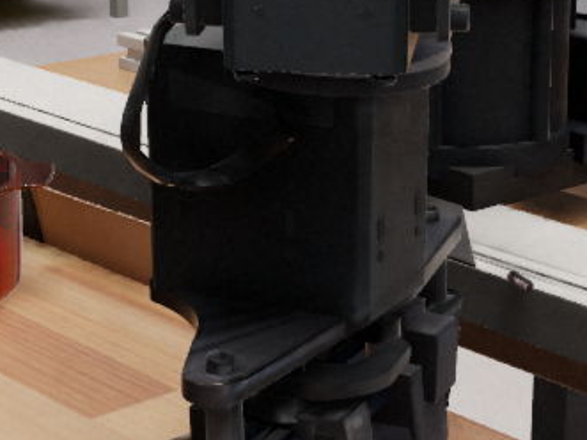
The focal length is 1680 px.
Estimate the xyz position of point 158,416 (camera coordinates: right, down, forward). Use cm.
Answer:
(-3.7, 5.3, 46.0)

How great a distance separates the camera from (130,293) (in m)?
0.553

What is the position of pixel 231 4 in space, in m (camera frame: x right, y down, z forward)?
(-0.010, -0.034, 0.267)

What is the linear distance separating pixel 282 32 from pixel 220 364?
0.055 metres

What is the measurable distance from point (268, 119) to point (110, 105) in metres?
0.493

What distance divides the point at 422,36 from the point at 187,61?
43 millimetres

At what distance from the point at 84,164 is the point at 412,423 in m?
0.414

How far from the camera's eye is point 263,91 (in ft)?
0.974

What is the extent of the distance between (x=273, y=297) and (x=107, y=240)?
0.880 feet

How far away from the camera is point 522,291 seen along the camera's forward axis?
0.542 meters

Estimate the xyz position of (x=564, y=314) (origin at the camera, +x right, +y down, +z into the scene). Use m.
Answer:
(0.086, 0.030, 0.529)

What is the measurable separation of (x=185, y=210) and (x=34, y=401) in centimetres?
17.5

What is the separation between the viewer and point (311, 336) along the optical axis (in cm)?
29.5

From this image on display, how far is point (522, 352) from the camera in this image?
23.10 inches

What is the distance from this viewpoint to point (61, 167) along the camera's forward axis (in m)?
0.741

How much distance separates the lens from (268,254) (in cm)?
30.6

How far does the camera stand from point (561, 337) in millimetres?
532

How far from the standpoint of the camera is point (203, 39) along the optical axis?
0.307 meters
